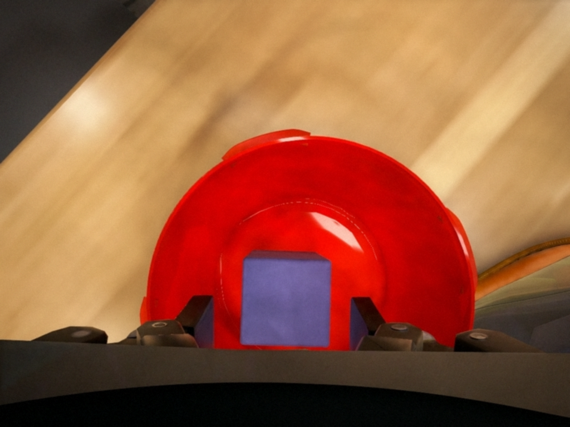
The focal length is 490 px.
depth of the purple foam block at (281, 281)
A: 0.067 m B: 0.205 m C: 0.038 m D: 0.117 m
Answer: B
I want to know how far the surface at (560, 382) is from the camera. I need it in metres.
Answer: 0.017 m
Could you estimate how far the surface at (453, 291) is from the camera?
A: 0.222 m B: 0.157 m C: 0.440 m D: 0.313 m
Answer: A
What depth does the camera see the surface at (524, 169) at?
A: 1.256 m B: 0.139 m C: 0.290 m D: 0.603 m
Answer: C
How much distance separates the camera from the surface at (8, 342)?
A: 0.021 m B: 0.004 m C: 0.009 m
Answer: A
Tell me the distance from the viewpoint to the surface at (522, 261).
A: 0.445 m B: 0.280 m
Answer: B
